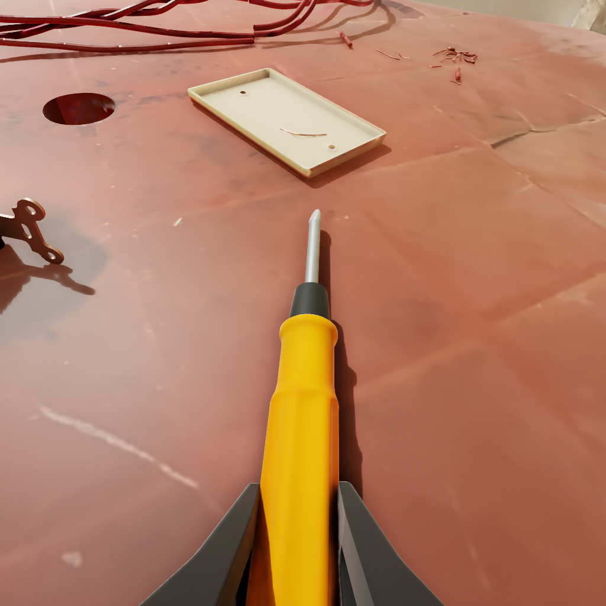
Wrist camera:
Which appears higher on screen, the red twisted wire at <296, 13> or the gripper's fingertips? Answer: the red twisted wire at <296, 13>
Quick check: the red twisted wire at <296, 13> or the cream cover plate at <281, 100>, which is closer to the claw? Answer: the cream cover plate
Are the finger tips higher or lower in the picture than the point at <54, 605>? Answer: higher
